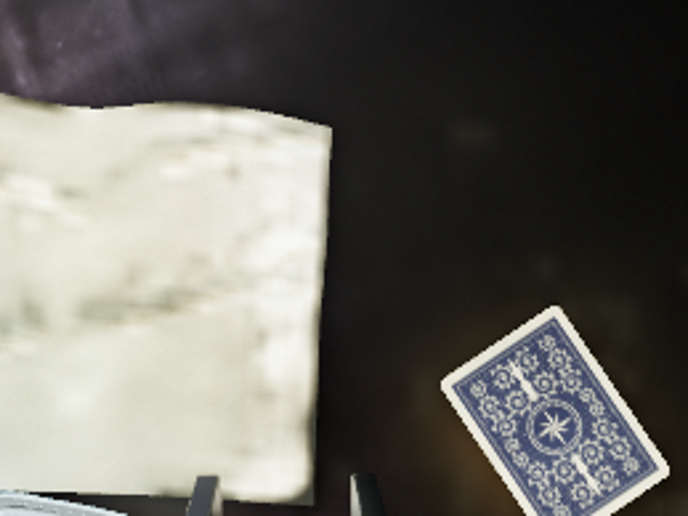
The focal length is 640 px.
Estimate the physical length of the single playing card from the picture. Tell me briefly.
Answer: 8.8 cm or so.
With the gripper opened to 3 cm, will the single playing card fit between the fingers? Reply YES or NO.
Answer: NO
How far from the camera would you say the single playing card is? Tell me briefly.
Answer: 28.0 cm, roughly.
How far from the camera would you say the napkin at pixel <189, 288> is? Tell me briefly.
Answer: Close to 28.6 cm.
